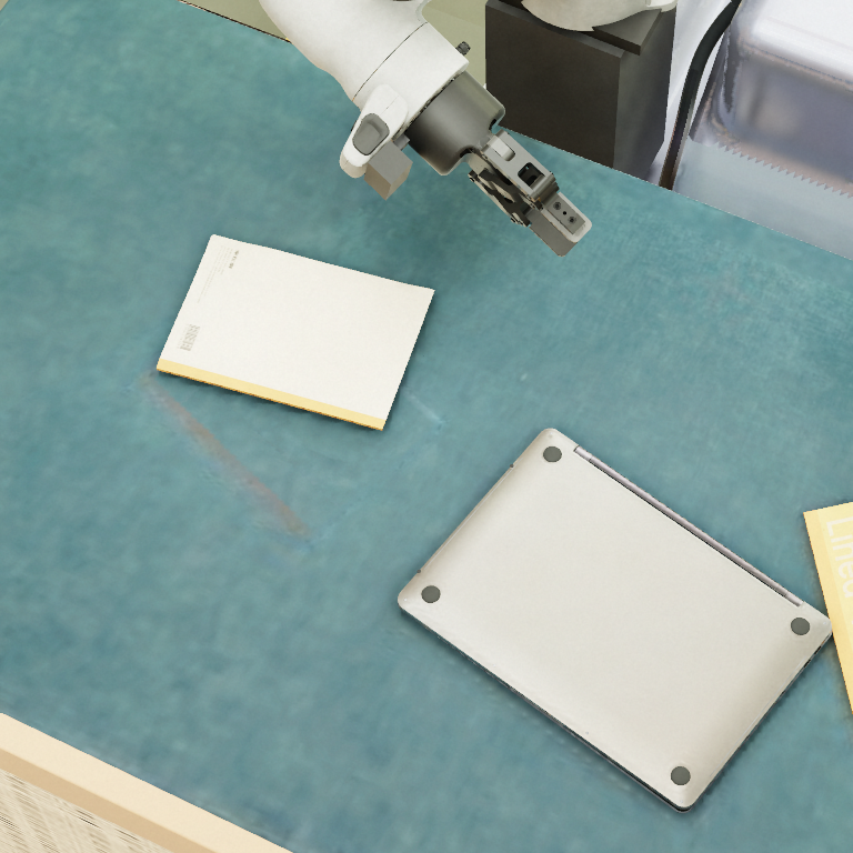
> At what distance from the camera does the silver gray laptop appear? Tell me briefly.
Approximately 236 cm.
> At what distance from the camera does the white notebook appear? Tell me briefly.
Approximately 248 cm.
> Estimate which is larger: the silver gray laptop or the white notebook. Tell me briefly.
Looks like the silver gray laptop.
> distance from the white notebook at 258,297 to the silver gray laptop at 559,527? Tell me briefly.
Looks like 35 cm.
